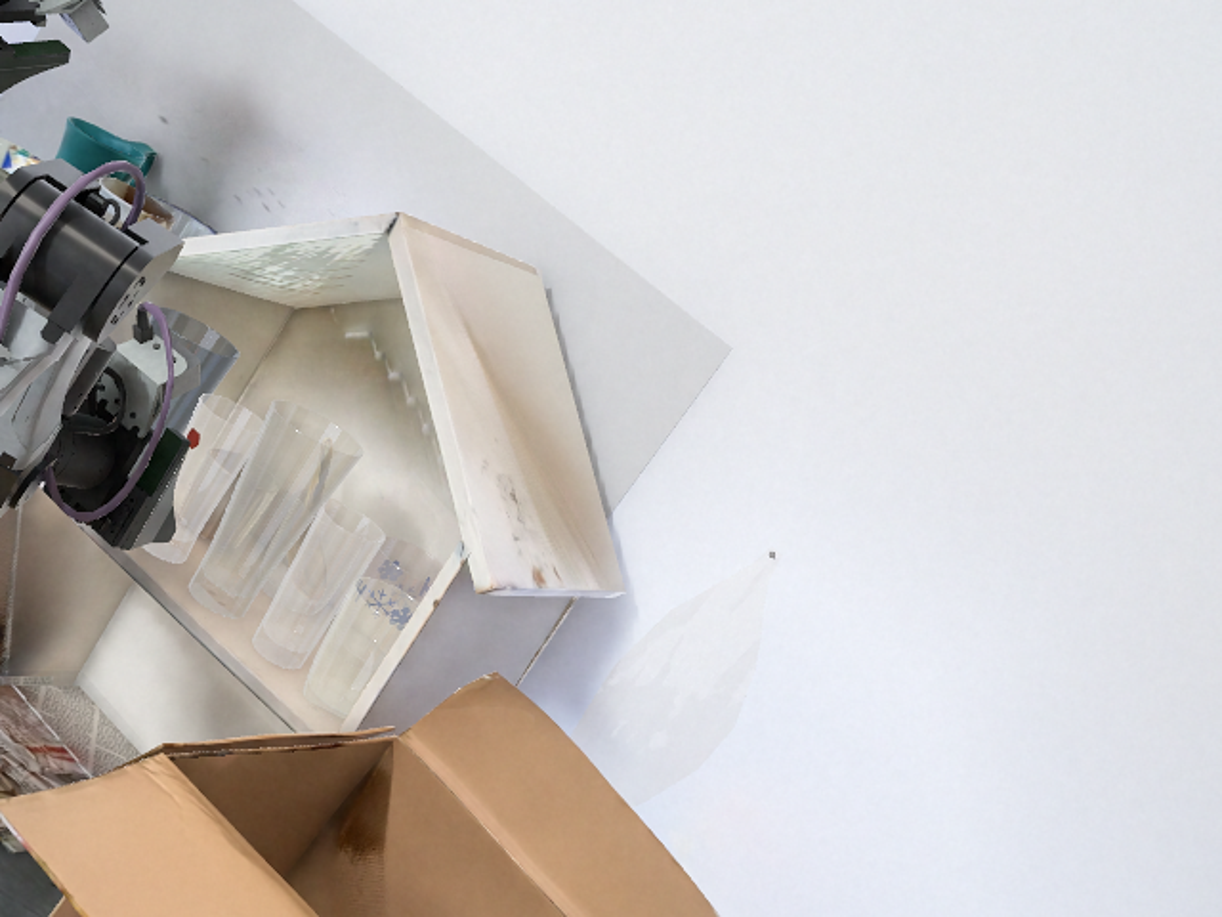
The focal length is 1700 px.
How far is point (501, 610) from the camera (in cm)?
138.2
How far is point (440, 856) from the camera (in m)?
1.246
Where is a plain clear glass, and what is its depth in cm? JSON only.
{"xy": [319, 566], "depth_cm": 136.5}
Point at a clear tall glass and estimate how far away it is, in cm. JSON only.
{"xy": [277, 507], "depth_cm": 138.7}
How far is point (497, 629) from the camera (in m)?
1.397
